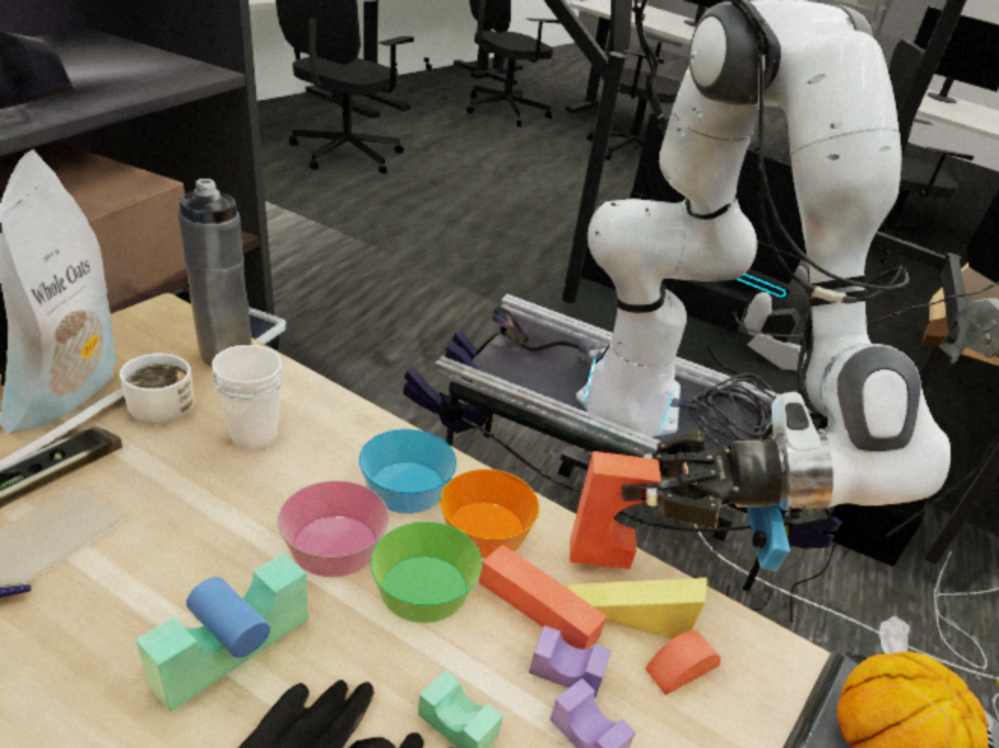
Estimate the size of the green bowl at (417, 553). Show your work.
True size ≈ 12.1 cm
Edges: (379, 589), (478, 550)
Apparent size = √((478 - 379)² + (589 - 550)²) = 106 px
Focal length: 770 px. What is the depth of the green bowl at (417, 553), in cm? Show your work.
Depth = focal length · true size / apparent size = 770 · 12.1 / 106 = 87.9 cm
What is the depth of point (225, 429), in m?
1.014
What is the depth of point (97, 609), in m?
0.780
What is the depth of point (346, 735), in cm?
71.9
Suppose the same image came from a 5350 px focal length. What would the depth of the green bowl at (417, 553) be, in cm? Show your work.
Depth = focal length · true size / apparent size = 5350 · 12.1 / 106 = 610.7 cm
